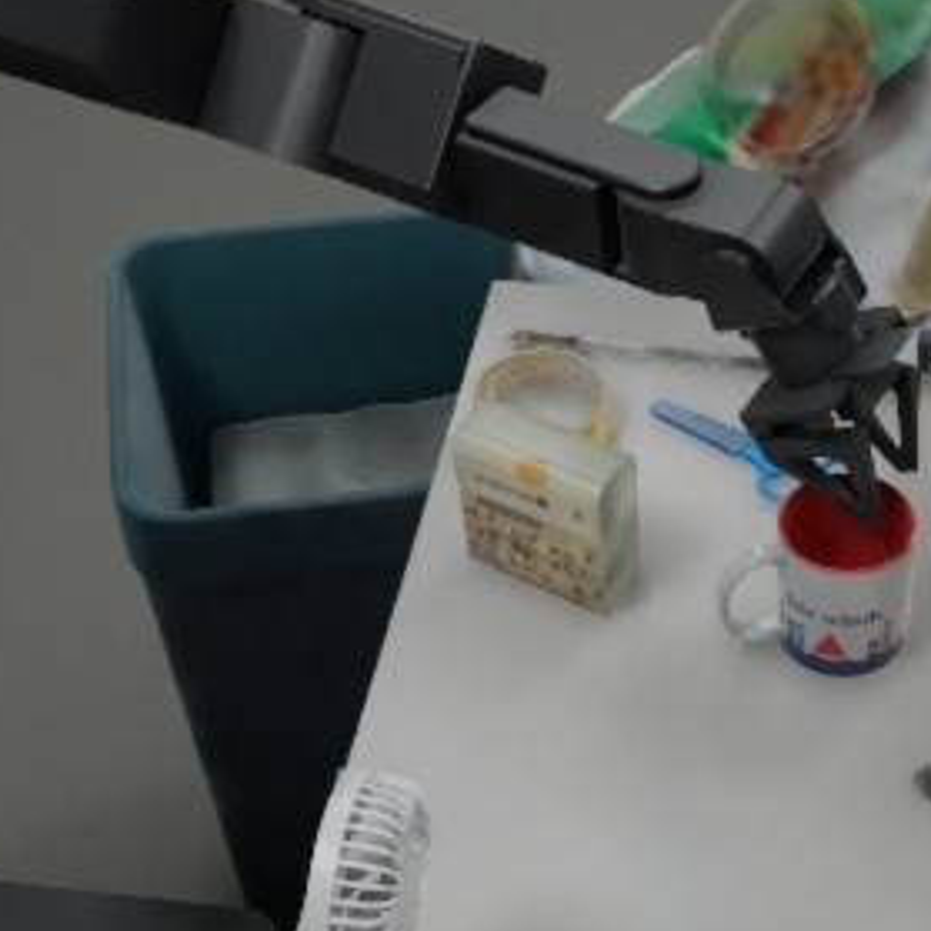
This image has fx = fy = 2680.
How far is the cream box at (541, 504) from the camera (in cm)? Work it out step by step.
True size ≈ 12.1 cm
Opposite edges: (454, 469), (639, 544)
Apparent size = √((639 - 454)² + (544 - 469)²) = 200 px
Depth = focal length × true size / apparent size = 2680 × 12.1 / 200 = 162.1 cm
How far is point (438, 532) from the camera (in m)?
1.683
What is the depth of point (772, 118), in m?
2.376
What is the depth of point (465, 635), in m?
1.627
